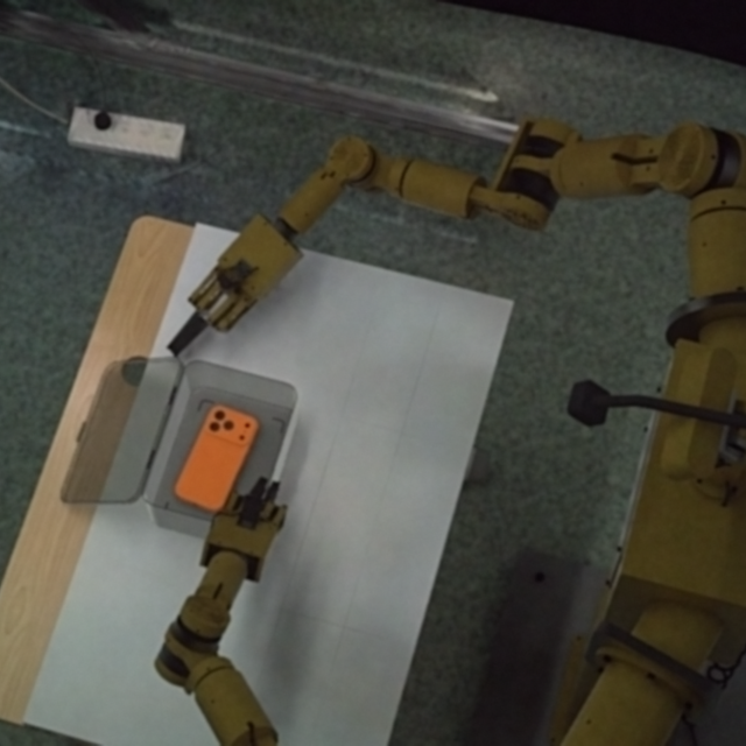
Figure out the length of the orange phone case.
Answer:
In real life, the orange phone case is about 0.5 feet long.
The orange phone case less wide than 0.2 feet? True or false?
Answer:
False.
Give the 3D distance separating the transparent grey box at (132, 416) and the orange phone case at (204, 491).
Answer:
The vector from the transparent grey box at (132, 416) to the orange phone case at (204, 491) has a length of 0.5 feet.
